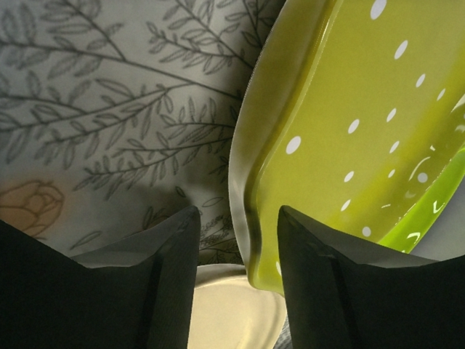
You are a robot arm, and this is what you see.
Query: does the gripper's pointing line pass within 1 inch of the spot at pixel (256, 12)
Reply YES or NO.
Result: NO
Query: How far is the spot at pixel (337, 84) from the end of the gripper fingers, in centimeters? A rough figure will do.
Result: 5 centimeters
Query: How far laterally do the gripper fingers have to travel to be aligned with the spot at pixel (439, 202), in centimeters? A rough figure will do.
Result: 19 centimeters right
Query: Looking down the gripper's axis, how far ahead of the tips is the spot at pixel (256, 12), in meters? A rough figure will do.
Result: 0.02 meters
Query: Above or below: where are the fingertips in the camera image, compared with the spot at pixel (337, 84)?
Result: below
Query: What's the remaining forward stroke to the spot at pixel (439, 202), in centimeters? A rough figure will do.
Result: 15 centimeters
